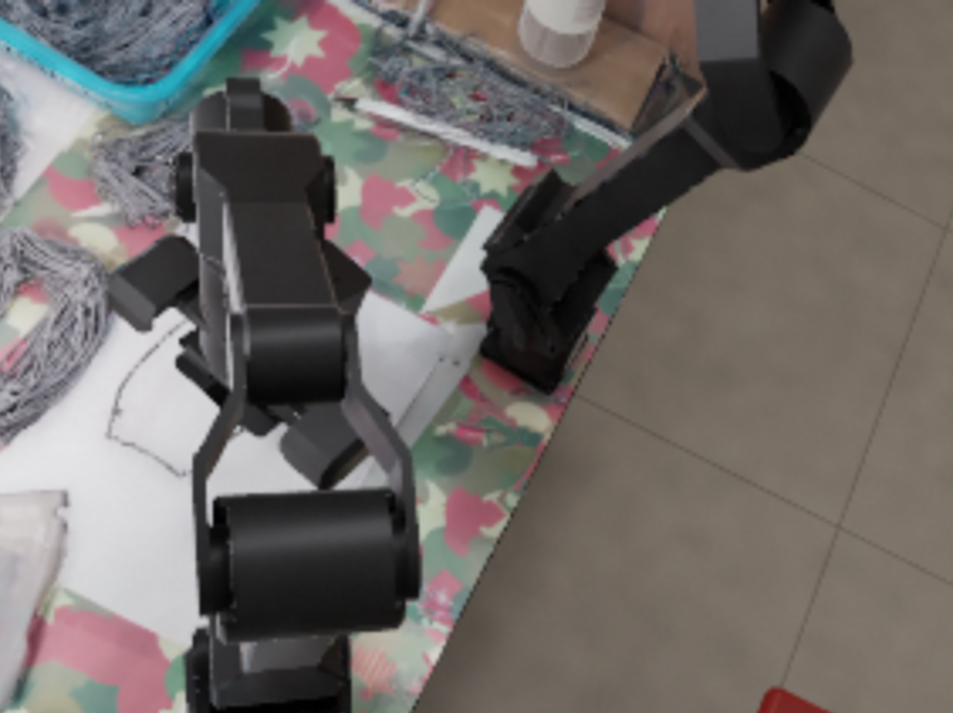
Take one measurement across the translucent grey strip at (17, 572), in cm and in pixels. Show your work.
True size ≈ 13.9 cm
Endpoints: (7, 702), (24, 490)
Size in the image = √((24 − 7)² + (702 − 490)²) = 213 px
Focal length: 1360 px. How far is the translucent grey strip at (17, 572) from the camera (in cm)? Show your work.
Depth = focal length × true size / size in the image = 1360 × 13.9 / 213 = 88.8 cm
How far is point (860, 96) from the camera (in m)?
2.280
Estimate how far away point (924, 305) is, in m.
2.125
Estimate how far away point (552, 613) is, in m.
1.743
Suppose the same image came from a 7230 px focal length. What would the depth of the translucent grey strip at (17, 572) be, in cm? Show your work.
Depth = focal length × true size / size in the image = 7230 × 13.9 / 213 = 471.8 cm
